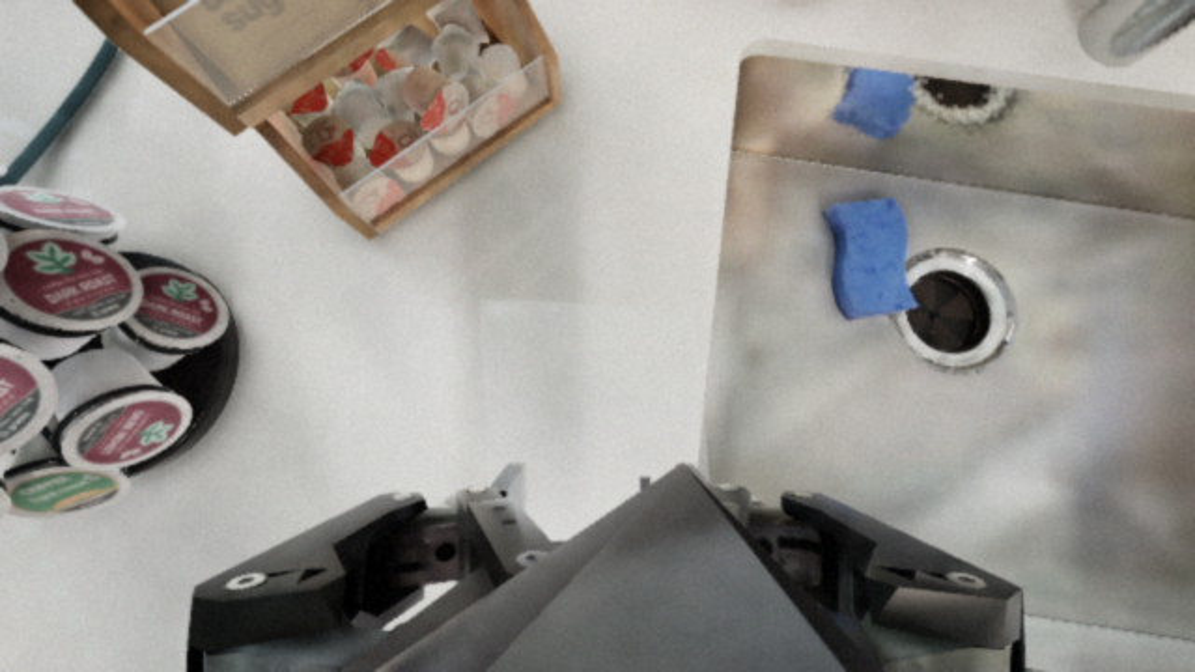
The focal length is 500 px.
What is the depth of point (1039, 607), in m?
0.461
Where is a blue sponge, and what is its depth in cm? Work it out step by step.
Pixel: (863, 282)
Opposite edges: (860, 201), (878, 315)
Apparent span = sqrt((878 - 860)**2 + (315 - 201)**2) = 115 px
Actual span ~ 11.5 cm
Distance from the camera = focal length * actual span / apparent span = 500 * 11.5 / 115 = 50.0 cm
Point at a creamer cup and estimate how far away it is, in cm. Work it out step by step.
Pixel: (443, 105)
Opposite edges: (411, 108), (451, 80)
Apparent span = sqrt((451 - 411)**2 + (108 - 80)**2) = 49 px
Actual span ~ 3.0 cm
Distance from the camera = focal length * actual span / apparent span = 500 * 3.0 / 49 = 30.6 cm
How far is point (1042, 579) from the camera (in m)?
0.466
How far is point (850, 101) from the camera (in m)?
0.430
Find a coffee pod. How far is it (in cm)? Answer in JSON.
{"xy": [64, 290], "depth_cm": 21.7}
